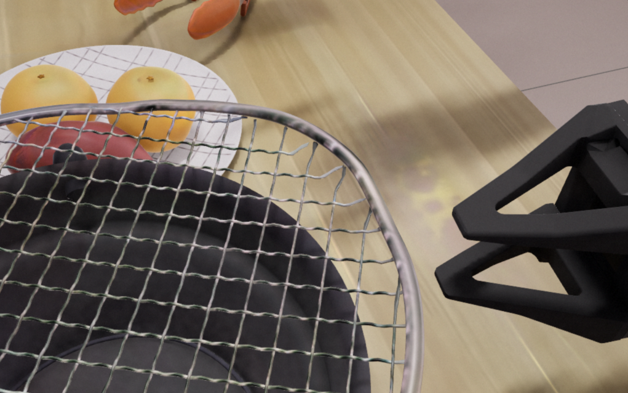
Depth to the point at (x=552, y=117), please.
About 177.2 centimeters
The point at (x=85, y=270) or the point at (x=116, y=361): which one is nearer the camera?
The point at (x=116, y=361)
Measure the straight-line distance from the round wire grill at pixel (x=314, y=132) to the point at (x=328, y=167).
About 25.1 centimeters
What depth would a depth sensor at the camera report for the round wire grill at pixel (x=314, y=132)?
About 29.1 centimeters
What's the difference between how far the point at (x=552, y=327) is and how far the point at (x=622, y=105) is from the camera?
About 18.3 centimeters
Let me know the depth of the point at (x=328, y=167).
About 54.1 centimeters
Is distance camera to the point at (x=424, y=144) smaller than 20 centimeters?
No
